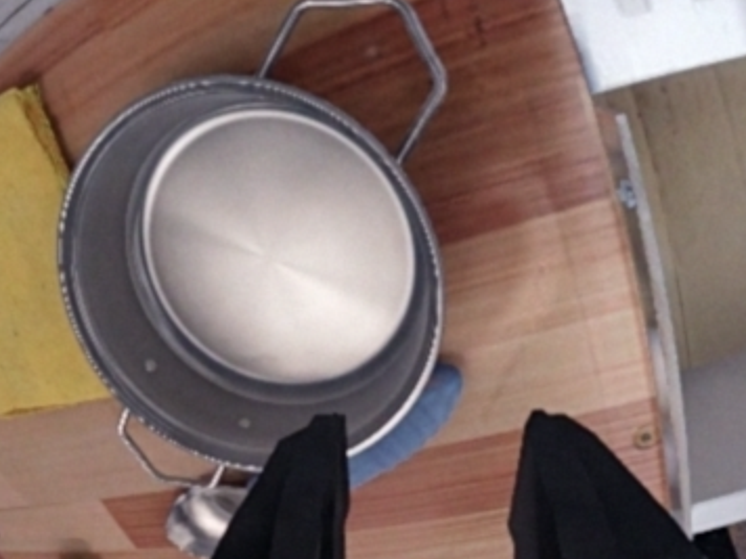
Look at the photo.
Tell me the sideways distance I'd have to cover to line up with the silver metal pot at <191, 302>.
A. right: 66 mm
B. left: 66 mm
B. left: 66 mm
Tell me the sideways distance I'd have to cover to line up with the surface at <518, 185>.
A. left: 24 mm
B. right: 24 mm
B. right: 24 mm
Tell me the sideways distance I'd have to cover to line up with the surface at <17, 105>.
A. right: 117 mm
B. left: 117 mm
B. left: 117 mm
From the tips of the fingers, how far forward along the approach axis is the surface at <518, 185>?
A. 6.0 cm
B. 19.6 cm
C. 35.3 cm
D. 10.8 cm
A. 6.0 cm
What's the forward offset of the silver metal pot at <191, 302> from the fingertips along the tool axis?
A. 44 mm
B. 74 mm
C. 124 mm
B. 74 mm
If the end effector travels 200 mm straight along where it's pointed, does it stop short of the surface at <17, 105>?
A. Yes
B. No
B. No
